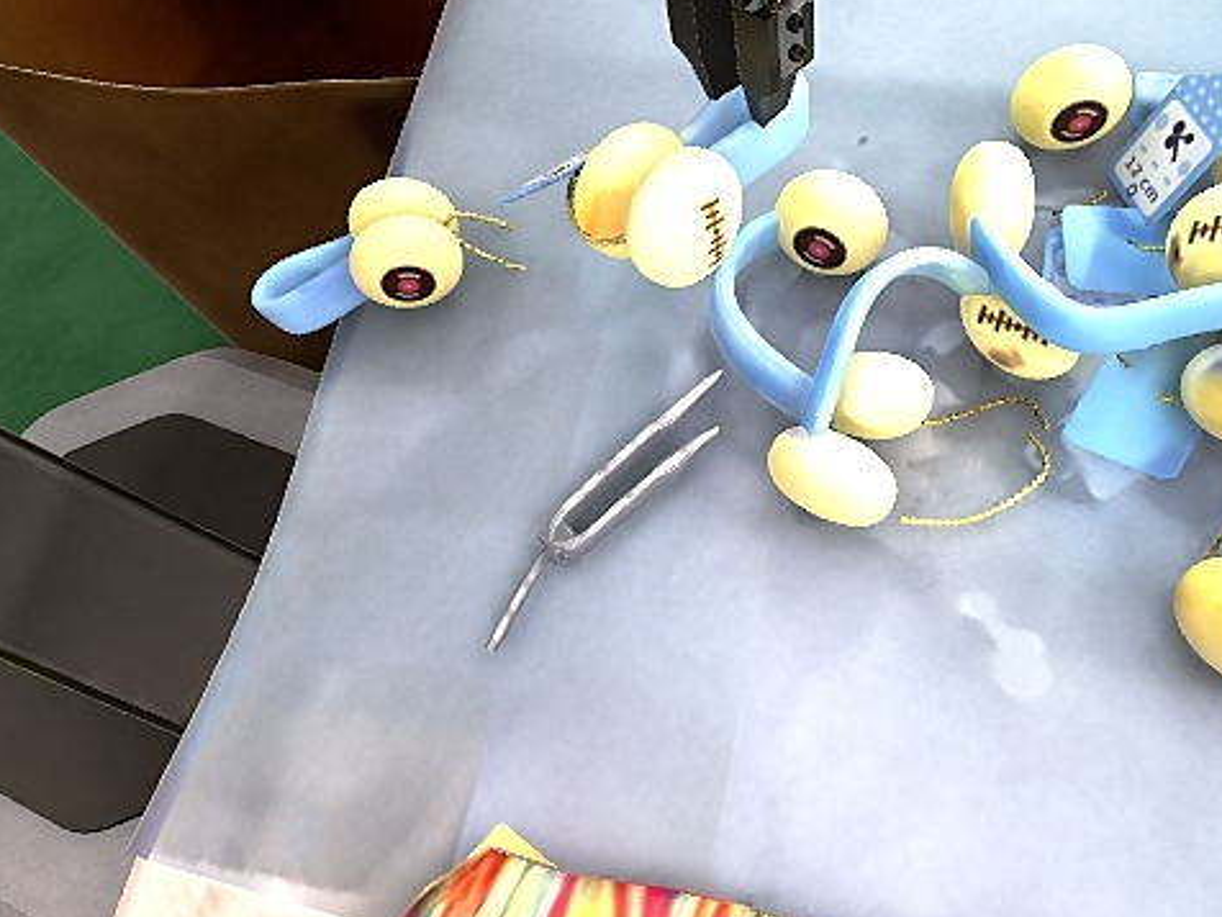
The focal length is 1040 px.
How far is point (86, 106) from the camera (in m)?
0.788
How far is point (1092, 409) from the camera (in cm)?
37.4
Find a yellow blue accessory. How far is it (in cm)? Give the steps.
Location: (655, 209)
Edge pixels: (639, 123), (719, 261)
Span in the image = √((719 − 639)² + (261 − 123)²) = 160 px
Physical span ≈ 4.7 cm
Distance from the camera = focal length × physical span / span in the image = 1040 × 4.7 / 160 = 30.6 cm
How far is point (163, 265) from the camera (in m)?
1.031
